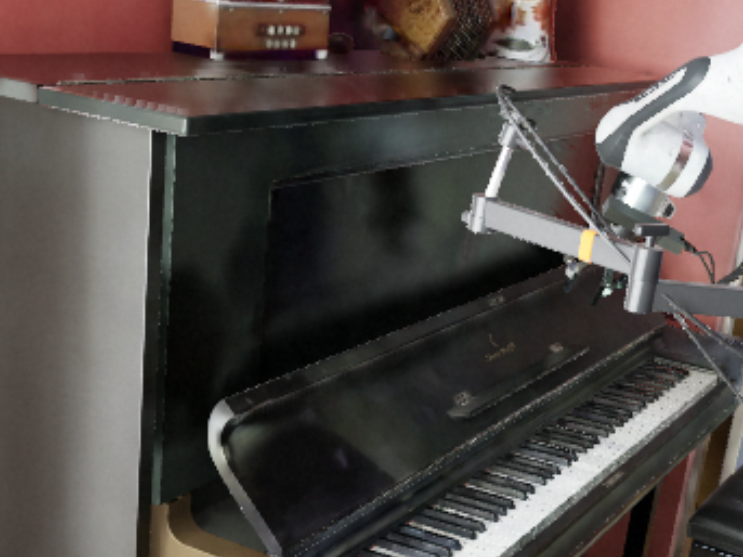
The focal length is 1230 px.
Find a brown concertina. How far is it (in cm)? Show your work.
Location: (438, 24)
Edges: (364, 6), (498, 21)
Apparent size = √((498 − 364)² + (21 − 6)²) = 135 px
Actual size ≈ 24.4 cm
Distance from the camera = focal length × actual size ÷ apparent size = 1230 × 24.4 ÷ 135 = 222.3 cm
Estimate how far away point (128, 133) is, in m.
1.283
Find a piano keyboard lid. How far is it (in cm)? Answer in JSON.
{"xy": [471, 356], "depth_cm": 196.2}
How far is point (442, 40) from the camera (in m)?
2.169
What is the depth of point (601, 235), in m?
1.030
